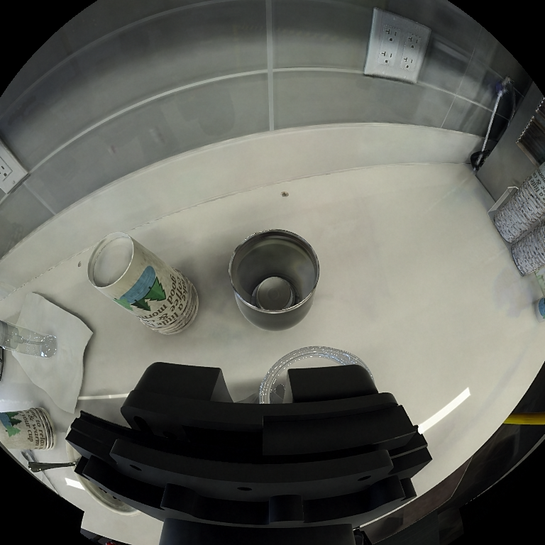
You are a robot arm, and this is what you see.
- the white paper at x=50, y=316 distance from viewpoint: 27.7 cm
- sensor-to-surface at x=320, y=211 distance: 35.8 cm
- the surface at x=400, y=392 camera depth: 23.9 cm
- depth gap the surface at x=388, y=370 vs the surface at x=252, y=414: 21.8 cm
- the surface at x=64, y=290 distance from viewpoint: 31.0 cm
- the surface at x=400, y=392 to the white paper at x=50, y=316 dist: 61.9 cm
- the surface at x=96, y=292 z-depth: 30.8 cm
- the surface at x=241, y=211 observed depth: 36.2 cm
